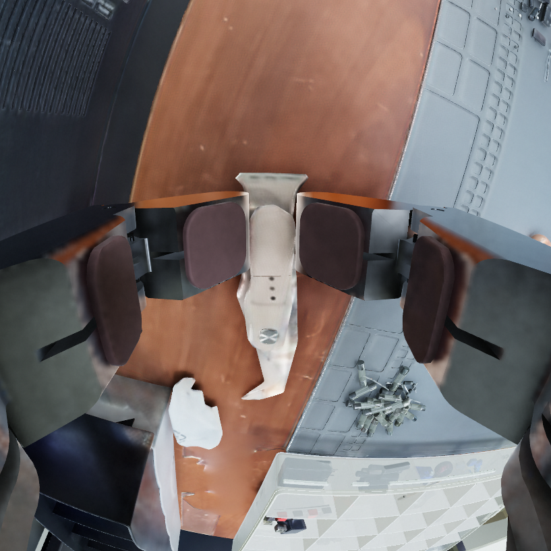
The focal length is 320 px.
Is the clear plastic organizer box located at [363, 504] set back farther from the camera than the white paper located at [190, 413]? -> yep
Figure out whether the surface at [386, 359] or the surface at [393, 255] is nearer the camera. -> surface at [393, 255]
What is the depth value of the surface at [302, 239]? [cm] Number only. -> 12.6
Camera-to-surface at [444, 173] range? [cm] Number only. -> 15.4
